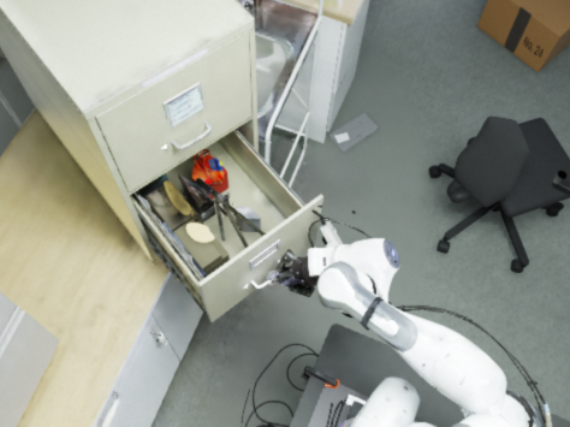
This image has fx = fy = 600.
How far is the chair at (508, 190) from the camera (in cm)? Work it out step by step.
Physical size ≈ 70.5 cm
Edges: (438, 251), (561, 146)
Size in pixels = √((561 - 438)² + (251 - 146)²) = 162 px
Depth = focal length · physical size / size in pixels = 600 · 70.5 / 162 = 261.1 cm
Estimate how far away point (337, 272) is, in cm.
124.4
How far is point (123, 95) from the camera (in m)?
1.11
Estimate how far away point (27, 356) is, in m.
1.43
